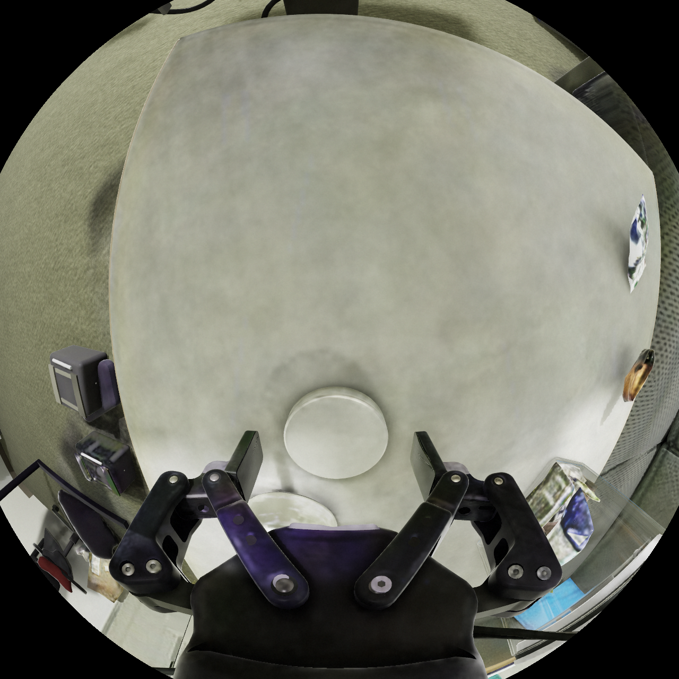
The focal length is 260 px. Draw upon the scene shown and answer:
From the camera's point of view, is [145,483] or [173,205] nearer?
[173,205]

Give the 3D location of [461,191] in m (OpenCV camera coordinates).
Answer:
(0.073, -0.089, 0.126)

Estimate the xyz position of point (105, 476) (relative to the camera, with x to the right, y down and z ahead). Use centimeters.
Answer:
(-85.5, 50.2, 58.2)

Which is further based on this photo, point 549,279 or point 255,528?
point 549,279

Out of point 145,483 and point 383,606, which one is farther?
point 145,483

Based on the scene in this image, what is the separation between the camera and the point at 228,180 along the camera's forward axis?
0.411 ft

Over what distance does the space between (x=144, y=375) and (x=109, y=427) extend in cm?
97.1

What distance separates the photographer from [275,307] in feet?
0.471

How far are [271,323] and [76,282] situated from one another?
3.244 feet

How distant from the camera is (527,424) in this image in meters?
0.164

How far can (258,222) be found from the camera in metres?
0.132

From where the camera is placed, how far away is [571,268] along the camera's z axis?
0.135 meters

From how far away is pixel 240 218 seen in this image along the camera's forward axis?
13.1 centimetres

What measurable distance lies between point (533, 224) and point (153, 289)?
25.8cm

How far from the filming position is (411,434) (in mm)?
163

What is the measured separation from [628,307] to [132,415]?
1.536ft

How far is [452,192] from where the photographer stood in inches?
4.99
